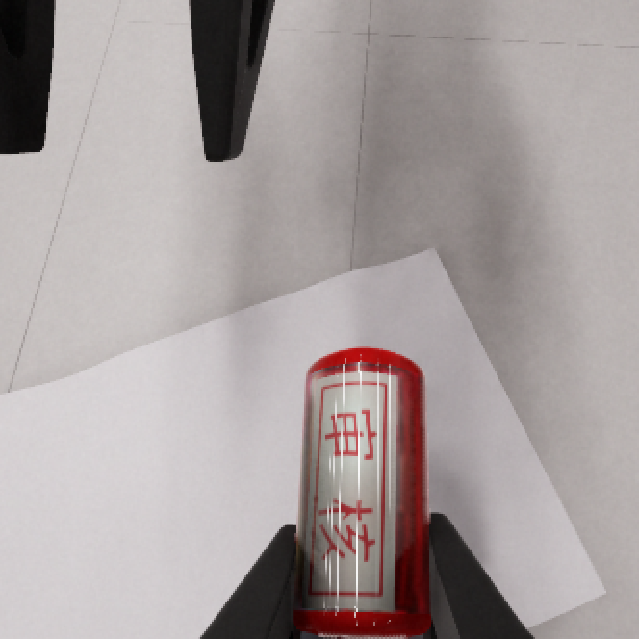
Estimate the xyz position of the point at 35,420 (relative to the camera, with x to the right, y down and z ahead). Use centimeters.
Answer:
(-7.5, 2.6, 18.8)

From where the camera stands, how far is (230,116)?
10.2 centimetres

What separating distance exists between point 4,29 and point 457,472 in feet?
0.46

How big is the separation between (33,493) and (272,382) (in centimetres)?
6.6

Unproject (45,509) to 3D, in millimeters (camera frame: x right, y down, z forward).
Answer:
(-69, 47, 181)

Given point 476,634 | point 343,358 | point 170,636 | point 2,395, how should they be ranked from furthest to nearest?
point 2,395
point 170,636
point 343,358
point 476,634

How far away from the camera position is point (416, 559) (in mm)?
95

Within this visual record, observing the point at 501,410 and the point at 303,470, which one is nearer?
the point at 303,470

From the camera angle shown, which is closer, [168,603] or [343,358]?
[343,358]

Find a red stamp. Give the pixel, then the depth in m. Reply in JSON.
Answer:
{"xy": [353, 603], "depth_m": 0.090}

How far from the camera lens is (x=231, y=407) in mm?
188

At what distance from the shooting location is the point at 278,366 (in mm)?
191

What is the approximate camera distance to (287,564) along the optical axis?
3.74 inches

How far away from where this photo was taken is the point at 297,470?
18.1 cm

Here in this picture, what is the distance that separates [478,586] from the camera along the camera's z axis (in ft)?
0.27

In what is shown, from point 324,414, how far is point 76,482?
106mm

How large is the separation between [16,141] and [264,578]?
0.07m

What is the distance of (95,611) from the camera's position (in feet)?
0.56
